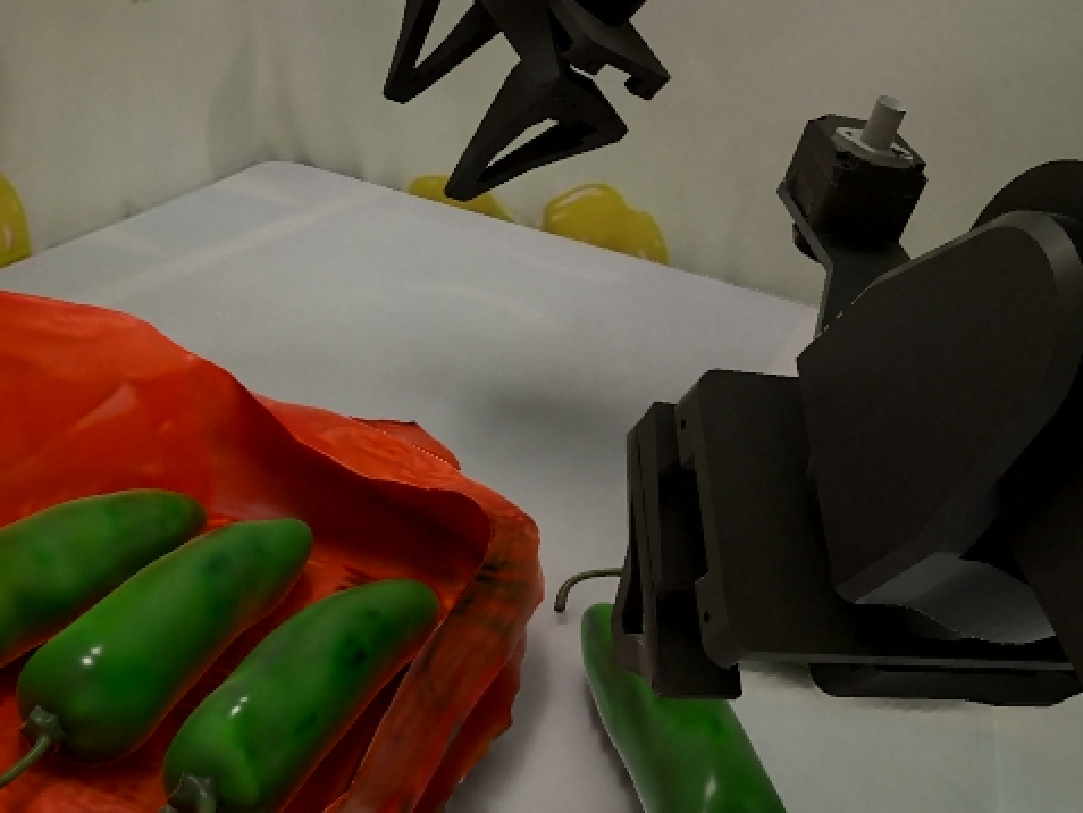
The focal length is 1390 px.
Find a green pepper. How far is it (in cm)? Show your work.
Position in the image: (80, 718)
Edges: (88, 611), (179, 701)
Size in the image = sqrt((179 - 88)**2 + (701 - 611)**2) = 128 px
True size ~ 3.6 cm
Distance = focal length * true size / size in the image = 1390 * 3.6 / 128 = 39.1 cm
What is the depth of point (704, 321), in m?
0.854
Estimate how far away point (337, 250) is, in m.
0.835
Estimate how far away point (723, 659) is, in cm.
29.0
